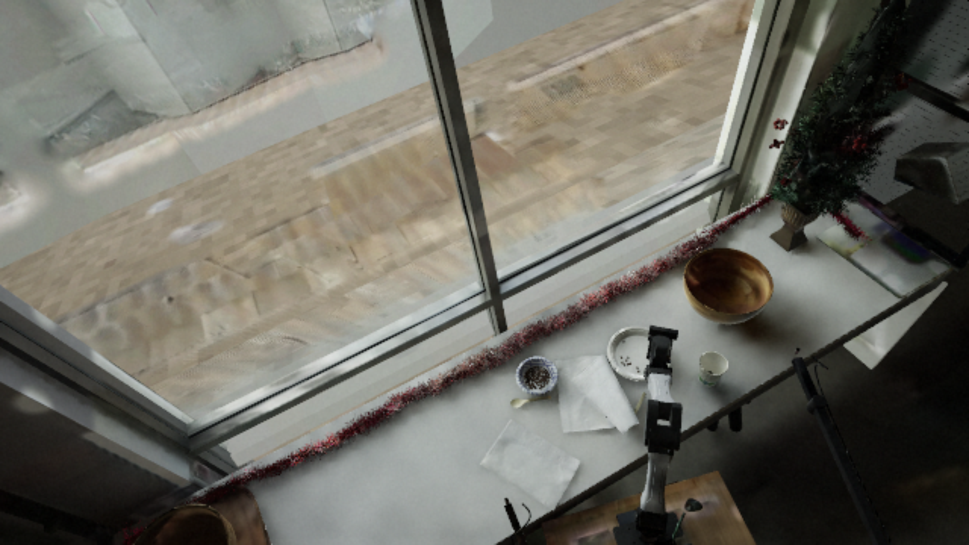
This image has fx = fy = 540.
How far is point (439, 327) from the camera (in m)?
2.096
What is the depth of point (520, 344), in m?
2.023
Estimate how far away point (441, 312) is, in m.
2.122
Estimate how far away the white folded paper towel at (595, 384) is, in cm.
198.2
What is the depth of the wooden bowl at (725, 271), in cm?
189.0
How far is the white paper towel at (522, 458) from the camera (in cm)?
177.4
